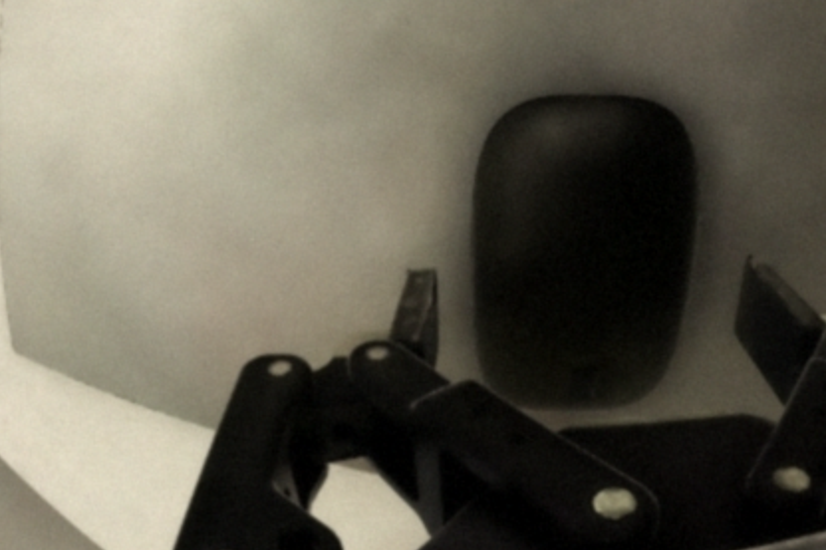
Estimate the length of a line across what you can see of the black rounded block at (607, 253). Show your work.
Actual span ≈ 6.6 cm
Edge pixels: (471, 253), (696, 253)
Span in pixels = 696 − 471 = 225 px
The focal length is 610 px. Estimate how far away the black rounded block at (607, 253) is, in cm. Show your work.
Depth = focal length × actual span ÷ span in pixels = 610 × 6.6 ÷ 225 = 17.9 cm
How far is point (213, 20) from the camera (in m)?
0.17
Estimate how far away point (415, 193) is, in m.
0.19
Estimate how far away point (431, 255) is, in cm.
19.6
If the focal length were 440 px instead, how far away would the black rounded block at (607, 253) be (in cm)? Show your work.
Depth = focal length × actual span ÷ span in pixels = 440 × 6.6 ÷ 225 = 12.9 cm
